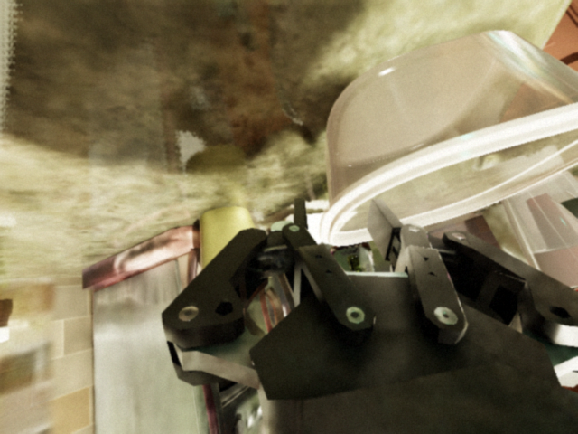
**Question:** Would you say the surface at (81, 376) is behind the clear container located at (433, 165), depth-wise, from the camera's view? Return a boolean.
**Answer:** True

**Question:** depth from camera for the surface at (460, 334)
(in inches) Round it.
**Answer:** It's about 3 inches away.

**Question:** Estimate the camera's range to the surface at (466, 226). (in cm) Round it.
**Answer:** 103 centimeters or so.

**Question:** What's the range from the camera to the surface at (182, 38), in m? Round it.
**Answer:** Roughly 0.12 meters from the viewpoint.

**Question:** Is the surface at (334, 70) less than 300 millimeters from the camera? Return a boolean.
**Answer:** True

